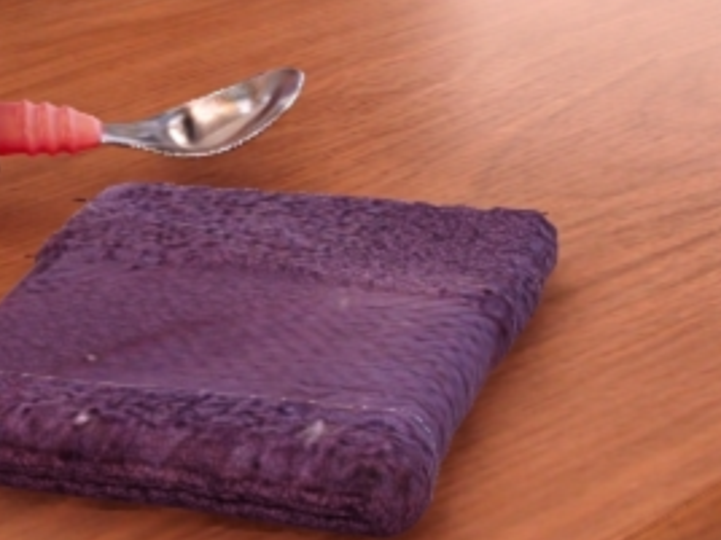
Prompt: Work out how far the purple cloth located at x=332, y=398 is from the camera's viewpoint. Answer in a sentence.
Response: Along the camera's viewing axis, the purple cloth located at x=332, y=398 is 10 inches out.

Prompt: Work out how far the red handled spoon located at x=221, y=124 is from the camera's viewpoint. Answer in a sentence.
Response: Along the camera's viewing axis, the red handled spoon located at x=221, y=124 is 15 inches out.

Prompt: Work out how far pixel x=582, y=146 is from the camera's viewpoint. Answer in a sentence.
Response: Along the camera's viewing axis, pixel x=582, y=146 is 16 inches out.

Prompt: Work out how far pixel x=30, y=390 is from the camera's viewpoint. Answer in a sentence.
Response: Along the camera's viewing axis, pixel x=30, y=390 is 10 inches out.

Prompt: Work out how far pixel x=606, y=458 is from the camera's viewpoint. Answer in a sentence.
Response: Along the camera's viewing axis, pixel x=606, y=458 is 11 inches out.

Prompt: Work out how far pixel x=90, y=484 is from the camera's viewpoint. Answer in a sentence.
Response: Along the camera's viewing axis, pixel x=90, y=484 is 10 inches out.

